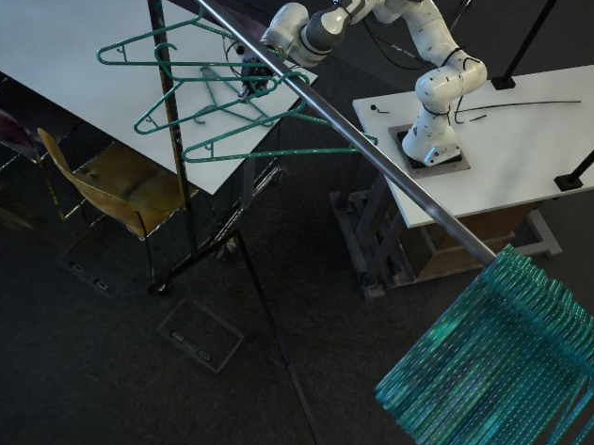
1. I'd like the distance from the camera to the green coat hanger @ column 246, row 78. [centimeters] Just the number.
127
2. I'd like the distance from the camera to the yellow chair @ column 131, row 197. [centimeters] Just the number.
214
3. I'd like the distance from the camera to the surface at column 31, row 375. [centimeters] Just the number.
210
